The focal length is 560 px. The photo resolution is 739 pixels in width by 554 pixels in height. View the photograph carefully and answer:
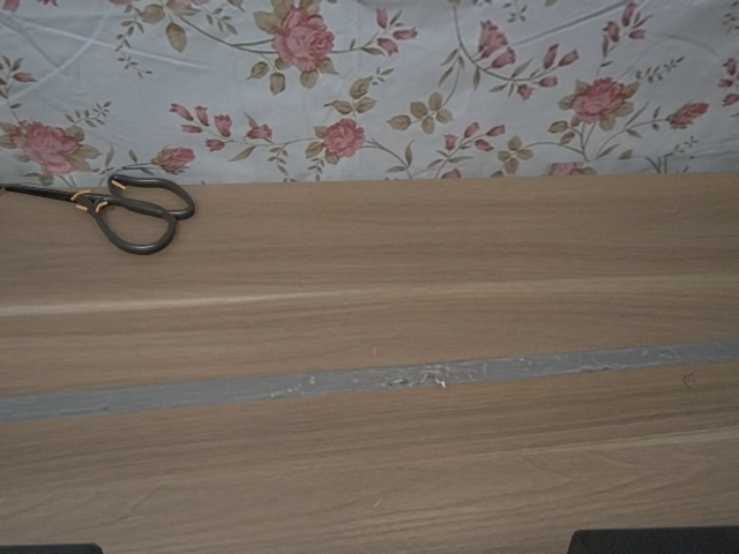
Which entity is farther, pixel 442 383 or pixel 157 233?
pixel 157 233

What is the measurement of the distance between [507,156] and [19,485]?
0.579 m

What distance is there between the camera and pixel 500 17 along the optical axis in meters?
0.536

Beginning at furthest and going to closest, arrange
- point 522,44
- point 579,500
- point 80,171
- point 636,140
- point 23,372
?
point 636,140 → point 80,171 → point 522,44 → point 23,372 → point 579,500

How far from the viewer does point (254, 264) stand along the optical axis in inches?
21.94

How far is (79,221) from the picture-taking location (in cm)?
58.4

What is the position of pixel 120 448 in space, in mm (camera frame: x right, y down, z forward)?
(-192, 132, 429)

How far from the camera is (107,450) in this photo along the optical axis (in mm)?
427

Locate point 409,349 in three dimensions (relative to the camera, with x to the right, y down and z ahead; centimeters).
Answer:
(3.6, 6.5, 50.2)

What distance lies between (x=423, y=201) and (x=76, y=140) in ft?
1.229

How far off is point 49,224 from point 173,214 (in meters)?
0.128

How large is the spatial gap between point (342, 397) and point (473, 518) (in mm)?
138

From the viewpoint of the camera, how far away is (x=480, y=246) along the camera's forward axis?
59.1cm

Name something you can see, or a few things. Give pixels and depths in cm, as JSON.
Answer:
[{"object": "black scissors", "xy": [142, 209], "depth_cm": 58.8}]

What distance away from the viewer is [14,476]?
0.411 metres

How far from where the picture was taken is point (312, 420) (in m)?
0.452

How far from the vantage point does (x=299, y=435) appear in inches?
17.45

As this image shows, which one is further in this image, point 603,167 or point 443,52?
point 603,167
